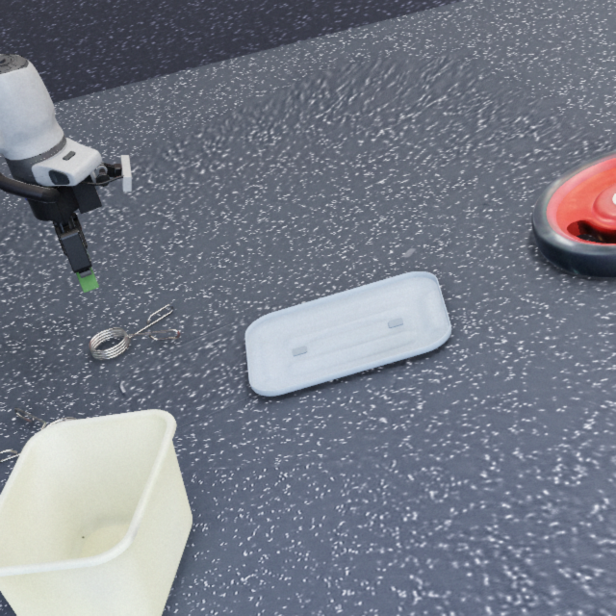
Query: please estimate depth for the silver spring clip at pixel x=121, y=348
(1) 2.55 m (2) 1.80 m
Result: 1
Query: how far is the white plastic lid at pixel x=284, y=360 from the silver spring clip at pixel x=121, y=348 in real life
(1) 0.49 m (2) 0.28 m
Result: 2
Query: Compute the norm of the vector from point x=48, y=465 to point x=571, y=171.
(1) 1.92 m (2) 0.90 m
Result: 2
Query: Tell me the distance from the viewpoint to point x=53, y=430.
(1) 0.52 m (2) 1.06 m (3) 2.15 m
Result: 3
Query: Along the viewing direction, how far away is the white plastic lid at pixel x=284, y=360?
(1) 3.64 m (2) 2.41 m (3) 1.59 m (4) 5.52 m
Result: 2
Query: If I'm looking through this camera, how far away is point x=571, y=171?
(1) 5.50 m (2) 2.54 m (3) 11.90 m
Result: 2
